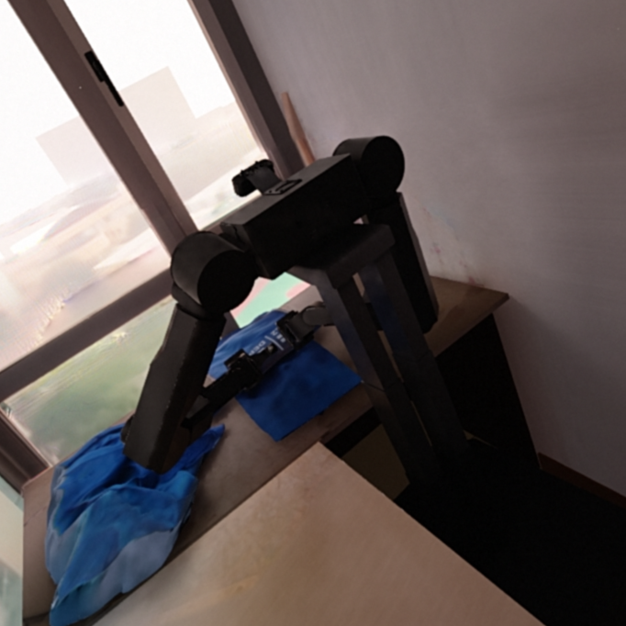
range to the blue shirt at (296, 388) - 134.8 centimeters.
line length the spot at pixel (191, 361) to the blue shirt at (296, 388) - 49.6 centimeters.
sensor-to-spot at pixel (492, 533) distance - 126.8 centimeters.
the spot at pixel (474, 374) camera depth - 167.6 centimeters.
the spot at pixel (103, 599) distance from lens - 101.5 centimeters.
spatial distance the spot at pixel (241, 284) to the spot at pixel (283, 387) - 55.4 centimeters.
